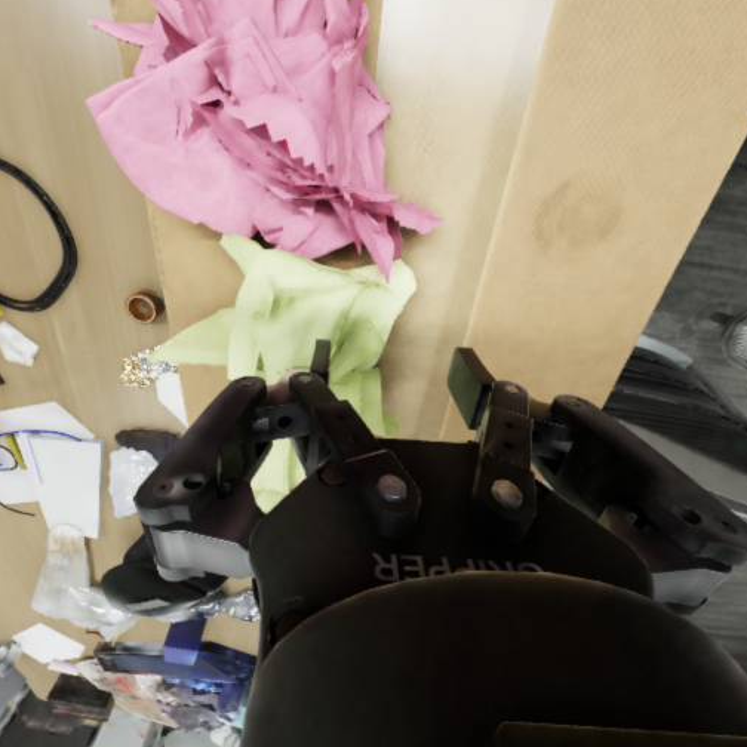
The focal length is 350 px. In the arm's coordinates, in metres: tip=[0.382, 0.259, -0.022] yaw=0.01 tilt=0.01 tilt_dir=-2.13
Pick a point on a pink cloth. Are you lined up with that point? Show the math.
Pink cloth: at (245, 54)
Spot straight below the gripper: (379, 314)
Error right in the image ~ -0.070 m
Error up in the image ~ 0.117 m
Image right, in the arm's axes = (cos(yaw), sin(yaw)) = (cos(0.01), sin(0.01)) = (1.000, 0.010)
Image up, in the arm's axes = (-sin(yaw), cos(yaw)) = (-0.010, 1.000)
Move = error right * image right + error up * image up = -0.070 * (1.000, 0.010) + 0.117 * (-0.010, 1.000) = (-0.071, 0.116) m
Goal = tip + move = (0.382, 0.259) + (-0.071, 0.116) = (0.311, 0.375) m
Distance to move = sqrt((-0.071)**2 + 0.116**2) = 0.136 m
Lined up (within 0.02 m)? 0.136 >= 0.02, so no
